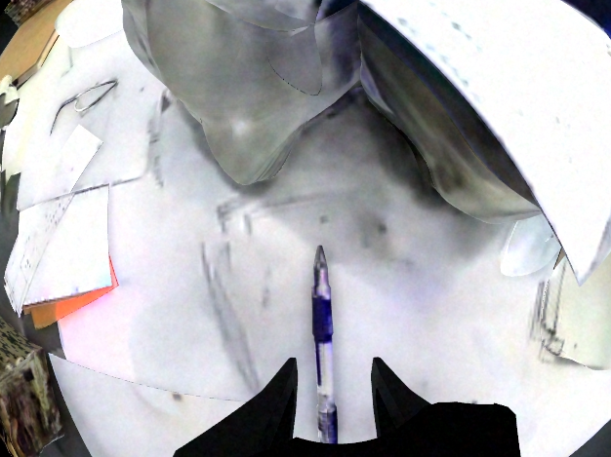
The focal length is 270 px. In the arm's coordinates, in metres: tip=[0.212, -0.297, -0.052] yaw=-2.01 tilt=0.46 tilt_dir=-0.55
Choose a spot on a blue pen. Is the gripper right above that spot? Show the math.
Blue pen: pixel (318, 327)
Going straight down, the gripper lands at: (330, 345)
Gap right in the image ≈ -0.006 m
Gap up in the image ≈ 0.011 m
Image right, in the arm's axes = (cos(yaw), sin(yaw)) = (cos(-2.01), sin(-2.01)) = (-0.425, -0.905)
Image up, in the arm's axes = (-sin(yaw), cos(yaw)) = (0.905, -0.425)
Move = gap right * image right + gap up * image up = -0.006 * (-0.425, -0.905) + 0.011 * (0.905, -0.425) = (0.013, 0.001) m
Goal = tip + move = (0.212, -0.297) + (0.013, 0.001) = (0.225, -0.296) m
Distance to move = sqrt(0.013^2 + 0.001^2) = 0.013 m
Lined up (within 0.02 m)? 0.013 < 0.02, so yes
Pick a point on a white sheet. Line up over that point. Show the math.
White sheet: pixel (77, 220)
Going straight down, the gripper lands at: (330, 345)
Gap right in the image ≈ -0.215 m
Gap up in the image ≈ 0.078 m
Image right, in the arm's axes = (cos(yaw), sin(yaw)) = (cos(-2.01), sin(-2.01)) = (-0.425, -0.905)
Image up, in the arm's axes = (-sin(yaw), cos(yaw)) = (0.905, -0.425)
Move = gap right * image right + gap up * image up = -0.215 * (-0.425, -0.905) + 0.078 * (0.905, -0.425) = (0.162, 0.161) m
Goal = tip + move = (0.212, -0.297) + (0.162, 0.161) = (0.374, -0.136) m
Distance to move = sqrt(0.162^2 + 0.161^2) = 0.228 m
Already lined up (within 0.02 m)? 0.228 >= 0.02, so no
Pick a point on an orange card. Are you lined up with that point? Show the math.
Orange card: pixel (51, 315)
Going straight down, the gripper lands at: (330, 345)
Gap right in the image ≈ -0.259 m
Gap up in the image ≈ -0.010 m (measured parallel to the ground, though from here the point appears above the landing spot)
Image right, in the arm's axes = (cos(yaw), sin(yaw)) = (cos(-2.01), sin(-2.01)) = (-0.425, -0.905)
Image up, in the arm's axes = (-sin(yaw), cos(yaw)) = (0.905, -0.425)
Move = gap right * image right + gap up * image up = -0.259 * (-0.425, -0.905) + (-0.010) * (0.905, -0.425) = (0.101, 0.239) m
Goal = tip + move = (0.212, -0.297) + (0.101, 0.239) = (0.313, -0.058) m
Distance to move = sqrt(0.101^2 + 0.239^2) = 0.259 m
Lined up (within 0.02 m)? 0.259 >= 0.02, so no
